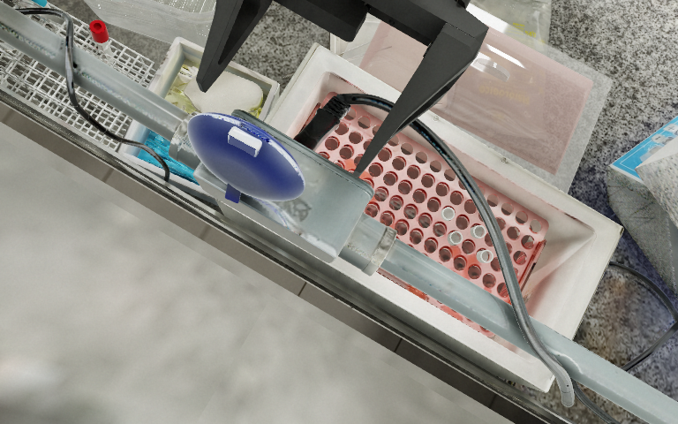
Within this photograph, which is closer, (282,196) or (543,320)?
(282,196)

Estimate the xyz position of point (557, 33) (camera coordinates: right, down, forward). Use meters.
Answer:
(0.286, -0.234, 0.714)

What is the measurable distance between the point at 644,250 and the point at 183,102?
1.864ft

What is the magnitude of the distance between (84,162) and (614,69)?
1282 millimetres

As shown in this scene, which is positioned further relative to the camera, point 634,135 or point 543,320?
point 634,135

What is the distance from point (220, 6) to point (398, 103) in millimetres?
94

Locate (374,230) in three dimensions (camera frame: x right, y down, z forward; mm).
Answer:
(21, 11, 317)

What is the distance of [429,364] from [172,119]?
51.42 inches

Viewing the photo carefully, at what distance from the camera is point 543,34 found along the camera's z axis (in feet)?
2.29

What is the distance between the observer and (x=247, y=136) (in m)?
0.24

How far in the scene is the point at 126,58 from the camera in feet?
2.10

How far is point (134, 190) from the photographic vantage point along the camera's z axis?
4.796ft

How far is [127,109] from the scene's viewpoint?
32.0 centimetres

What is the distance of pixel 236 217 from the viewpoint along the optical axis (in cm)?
51.5

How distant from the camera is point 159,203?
1465 millimetres

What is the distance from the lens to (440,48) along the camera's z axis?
24.8cm

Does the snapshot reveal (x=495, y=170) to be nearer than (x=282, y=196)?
No
